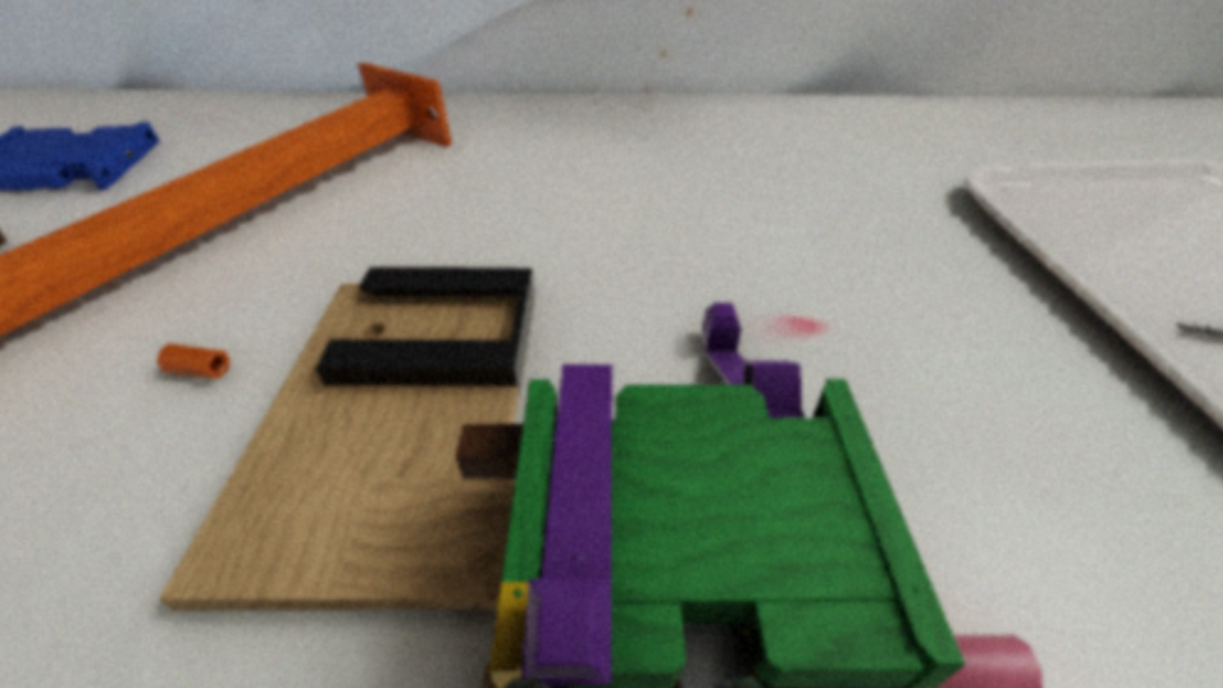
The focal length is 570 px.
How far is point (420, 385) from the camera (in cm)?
22.0
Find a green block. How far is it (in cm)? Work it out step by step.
Location: (689, 526)
Endpoints: (766, 414), (766, 685)
Size in the image = 685 − 414 = 271 px
Physical size ≈ 5.8 cm
Distance = focal length × physical size ÷ size in the image = 570 × 5.8 ÷ 271 = 12.2 cm
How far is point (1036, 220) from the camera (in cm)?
32.5
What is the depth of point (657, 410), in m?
0.144
